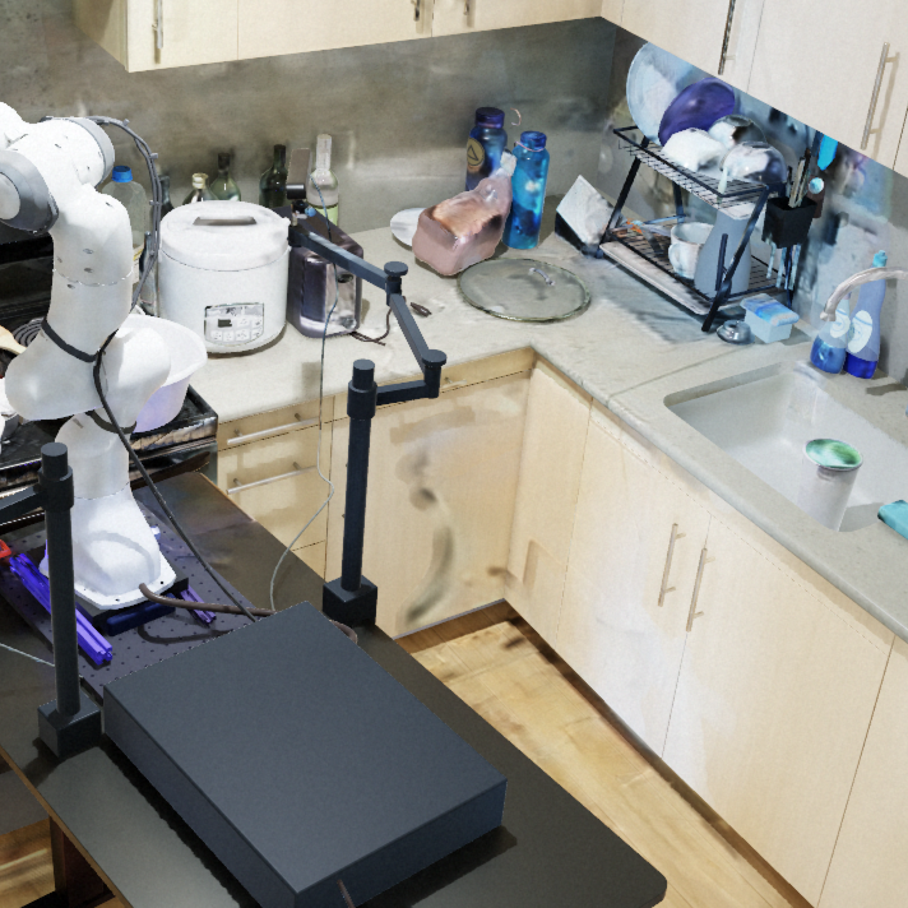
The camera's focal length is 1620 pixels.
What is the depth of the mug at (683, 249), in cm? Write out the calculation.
Real span: about 12.8 cm
Edge pixels: (675, 271), (694, 222)
Apparent span = sqrt((694 - 675)^2 + (271 - 222)^2) = 53 px
Distance from the camera = focal length * real span / apparent span = 1620 * 12.8 / 53 = 391.2 cm
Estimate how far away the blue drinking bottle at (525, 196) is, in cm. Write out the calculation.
Real span: about 28.6 cm
Edge pixels: (519, 249), (533, 131)
Apparent span = sqrt((533 - 519)^2 + (249 - 131)^2) = 119 px
Distance from the camera = focal length * real span / apparent span = 1620 * 28.6 / 119 = 389.3 cm
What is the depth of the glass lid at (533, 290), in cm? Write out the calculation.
Real span: about 30.4 cm
Edge pixels: (458, 290), (588, 290)
Apparent span = 588 - 458 = 130 px
Distance from the camera = focal length * real span / apparent span = 1620 * 30.4 / 130 = 378.8 cm
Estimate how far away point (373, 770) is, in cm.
221.7
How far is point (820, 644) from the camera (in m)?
3.030
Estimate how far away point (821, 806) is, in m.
3.137
